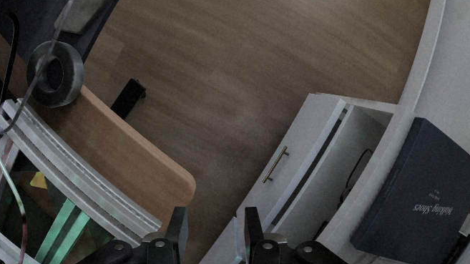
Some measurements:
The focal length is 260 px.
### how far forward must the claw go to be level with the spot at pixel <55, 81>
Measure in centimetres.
That'd be 14.5cm.

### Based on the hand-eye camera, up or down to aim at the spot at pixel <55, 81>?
Shift up, then it points at the spot at pixel <55, 81>.

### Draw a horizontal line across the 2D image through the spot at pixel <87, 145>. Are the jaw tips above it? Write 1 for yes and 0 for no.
0.

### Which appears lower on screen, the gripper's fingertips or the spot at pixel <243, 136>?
In the image, the gripper's fingertips appear lower than the spot at pixel <243, 136>.

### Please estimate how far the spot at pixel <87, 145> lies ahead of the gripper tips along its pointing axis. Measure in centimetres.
The spot at pixel <87, 145>: 14.3cm.

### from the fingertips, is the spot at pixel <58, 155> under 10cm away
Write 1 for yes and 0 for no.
0

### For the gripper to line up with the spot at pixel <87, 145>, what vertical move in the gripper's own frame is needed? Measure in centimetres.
0.5cm up.

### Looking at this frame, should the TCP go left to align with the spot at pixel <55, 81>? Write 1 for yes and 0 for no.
1

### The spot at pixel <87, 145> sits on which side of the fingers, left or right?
Left, as far as I can tell.

